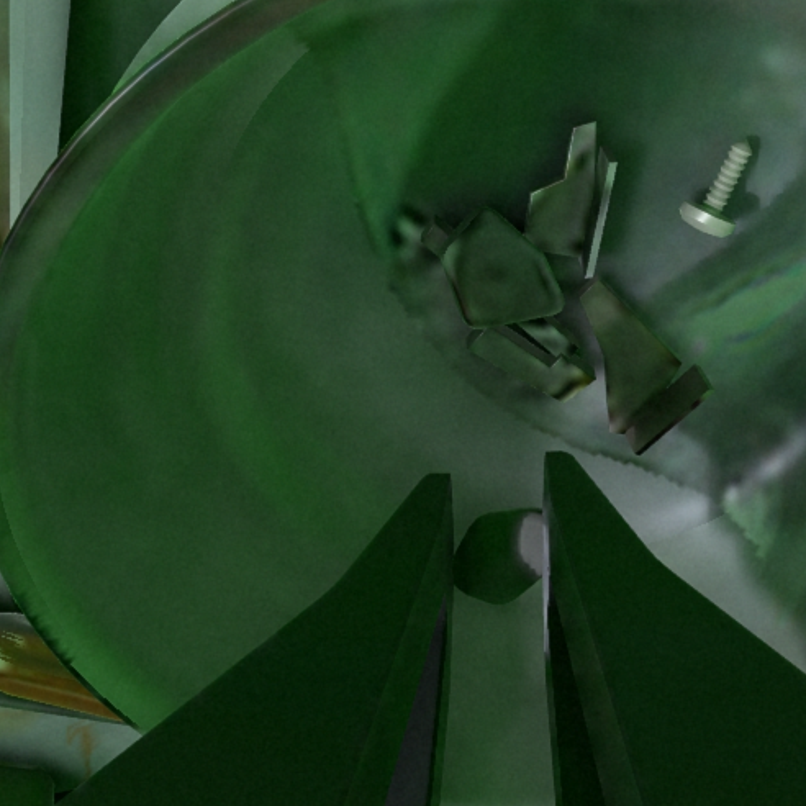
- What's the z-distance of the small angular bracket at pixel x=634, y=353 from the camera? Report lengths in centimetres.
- 14.5 cm
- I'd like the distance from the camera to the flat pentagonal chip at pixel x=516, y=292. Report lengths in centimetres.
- 13.4 cm
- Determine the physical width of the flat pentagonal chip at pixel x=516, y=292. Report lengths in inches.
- 0.5 in
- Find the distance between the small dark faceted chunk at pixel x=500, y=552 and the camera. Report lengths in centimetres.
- 11.8 cm
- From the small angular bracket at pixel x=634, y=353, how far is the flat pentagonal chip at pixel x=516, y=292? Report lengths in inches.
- 0.9 in
